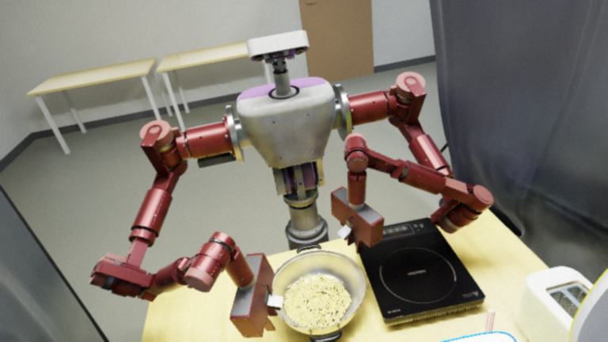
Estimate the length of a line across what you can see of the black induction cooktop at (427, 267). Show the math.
Physical span ~ 28.3 cm
Edge pixels: (371, 289), (458, 256)
Span in pixels = sqrt((458 - 371)**2 + (289 - 256)**2) = 93 px
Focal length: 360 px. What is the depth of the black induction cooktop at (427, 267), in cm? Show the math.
Distance from the camera = focal length * physical span / span in pixels = 360 * 28.3 / 93 = 109.5 cm
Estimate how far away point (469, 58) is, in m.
1.860
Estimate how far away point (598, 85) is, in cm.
117.0
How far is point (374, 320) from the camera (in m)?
0.998
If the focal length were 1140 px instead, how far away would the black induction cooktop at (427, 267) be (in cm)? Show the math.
Distance from the camera = focal length * physical span / span in pixels = 1140 * 28.3 / 93 = 346.9 cm
